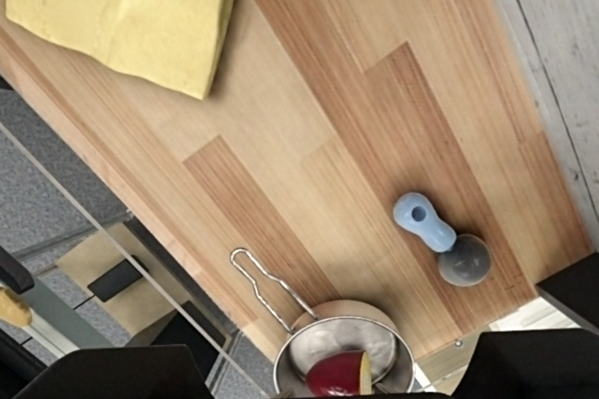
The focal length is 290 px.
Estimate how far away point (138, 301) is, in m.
0.783
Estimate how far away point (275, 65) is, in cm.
16.5
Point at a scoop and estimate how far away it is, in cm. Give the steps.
Position in the image: (414, 210)
Endpoints: (400, 197), (482, 279)
Span in the image = √((482 - 400)² + (279 - 197)²) = 116 px
Physical span ≈ 7.7 cm
Distance from the camera = focal length · physical span / span in the image = 290 · 7.7 / 116 = 19.2 cm
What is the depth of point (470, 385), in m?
0.051
